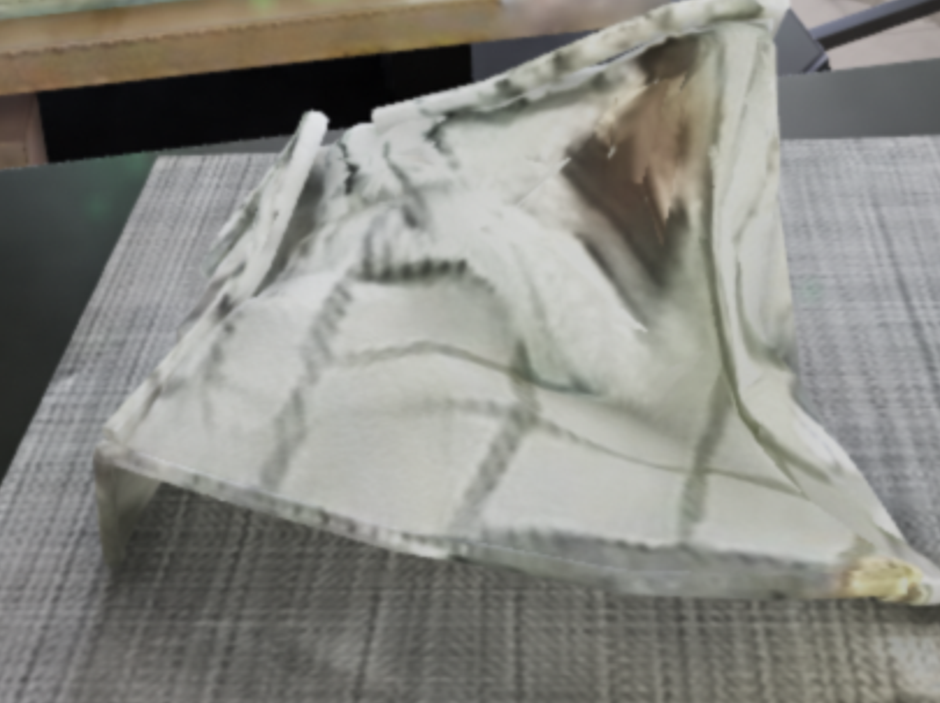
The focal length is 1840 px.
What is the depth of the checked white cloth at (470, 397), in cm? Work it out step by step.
True size ≈ 15.8 cm
Edge pixels: (97, 504), (793, 306)
Size in the image = √((793 − 97)² + (504 − 306)²) = 724 px
Distance from the camera = focal length × true size / size in the image = 1840 × 15.8 / 724 = 40.2 cm
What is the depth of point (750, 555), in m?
0.325
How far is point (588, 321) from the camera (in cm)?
38.5
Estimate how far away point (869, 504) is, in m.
0.387
